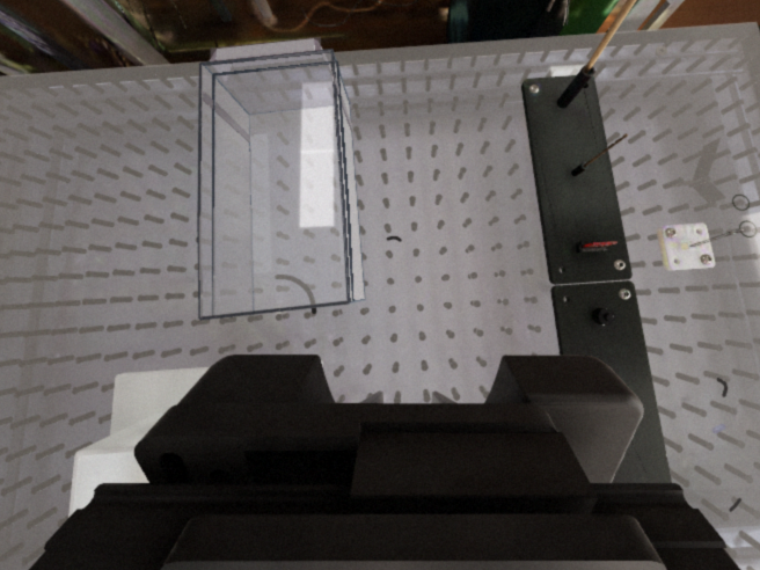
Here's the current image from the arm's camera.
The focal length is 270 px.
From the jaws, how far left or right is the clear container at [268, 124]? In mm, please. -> Best guess: 135 mm left.
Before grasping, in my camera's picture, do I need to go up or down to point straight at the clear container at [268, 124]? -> It has to go up to point at the clear container at [268, 124].
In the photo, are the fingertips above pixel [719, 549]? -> Yes.
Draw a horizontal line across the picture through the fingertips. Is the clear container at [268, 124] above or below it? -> The clear container at [268, 124] appears above the fingertips in the picture.
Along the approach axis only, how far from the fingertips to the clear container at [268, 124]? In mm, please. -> That'd be 180 mm.
